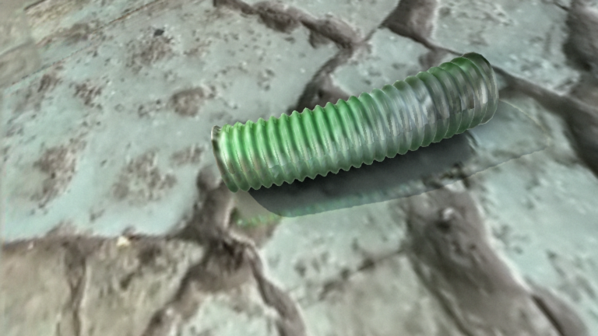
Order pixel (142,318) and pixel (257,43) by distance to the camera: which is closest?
pixel (142,318)

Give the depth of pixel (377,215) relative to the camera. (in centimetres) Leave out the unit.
12.9

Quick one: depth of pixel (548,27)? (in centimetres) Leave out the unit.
15.6

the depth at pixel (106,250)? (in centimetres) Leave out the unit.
13.7

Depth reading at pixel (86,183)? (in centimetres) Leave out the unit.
15.4

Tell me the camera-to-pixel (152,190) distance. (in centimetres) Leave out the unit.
14.7

